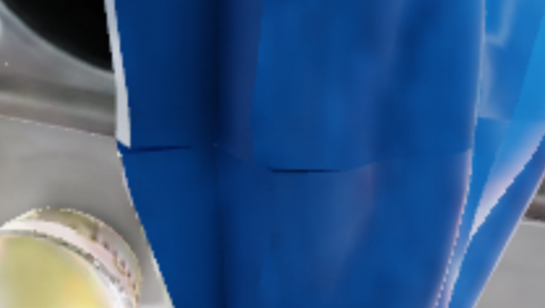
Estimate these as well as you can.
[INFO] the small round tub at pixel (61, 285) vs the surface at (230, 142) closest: the surface at (230, 142)
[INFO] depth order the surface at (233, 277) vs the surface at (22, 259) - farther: the surface at (22, 259)
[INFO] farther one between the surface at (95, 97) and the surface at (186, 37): the surface at (95, 97)
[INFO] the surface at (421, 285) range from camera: 0.083 m
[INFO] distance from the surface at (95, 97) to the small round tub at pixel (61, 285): 0.115 m
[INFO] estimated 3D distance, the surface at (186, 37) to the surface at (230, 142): 0.013 m
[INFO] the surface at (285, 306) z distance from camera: 0.078 m
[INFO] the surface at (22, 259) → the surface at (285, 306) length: 0.337 m
